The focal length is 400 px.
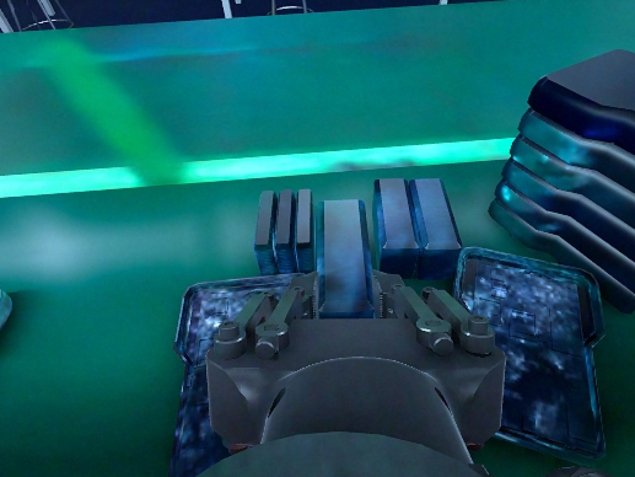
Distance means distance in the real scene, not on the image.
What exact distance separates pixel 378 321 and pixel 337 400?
6.7 cm

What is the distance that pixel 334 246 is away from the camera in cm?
23.3

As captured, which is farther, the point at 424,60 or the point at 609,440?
the point at 424,60

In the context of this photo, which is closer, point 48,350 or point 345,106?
point 48,350

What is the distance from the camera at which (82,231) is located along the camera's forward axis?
0.407 m

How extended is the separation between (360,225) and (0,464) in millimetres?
280

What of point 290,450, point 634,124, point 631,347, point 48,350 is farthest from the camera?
point 48,350

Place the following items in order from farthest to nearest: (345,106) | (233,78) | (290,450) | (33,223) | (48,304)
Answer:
(233,78) > (345,106) > (33,223) > (48,304) > (290,450)

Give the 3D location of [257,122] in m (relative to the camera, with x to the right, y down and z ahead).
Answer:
(-0.080, -0.155, 0.525)

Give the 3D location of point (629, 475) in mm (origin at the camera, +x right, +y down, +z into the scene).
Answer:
(191, 144, 243)

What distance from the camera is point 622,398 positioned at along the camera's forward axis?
27.2cm

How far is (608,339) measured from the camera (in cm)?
30.0

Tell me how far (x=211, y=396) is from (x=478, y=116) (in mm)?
501

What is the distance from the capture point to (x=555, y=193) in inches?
12.20

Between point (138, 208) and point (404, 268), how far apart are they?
28.6 cm

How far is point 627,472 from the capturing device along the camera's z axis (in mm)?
244

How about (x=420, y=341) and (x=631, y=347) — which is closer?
(x=420, y=341)

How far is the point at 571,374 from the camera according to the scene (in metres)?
0.264

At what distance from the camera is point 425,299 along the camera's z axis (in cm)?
16.6

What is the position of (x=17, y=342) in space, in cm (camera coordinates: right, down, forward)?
(-24.0, 8.3, 32.8)

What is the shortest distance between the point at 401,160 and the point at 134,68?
48.4 cm

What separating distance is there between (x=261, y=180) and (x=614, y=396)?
36.4 cm

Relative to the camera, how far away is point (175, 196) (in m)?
0.436
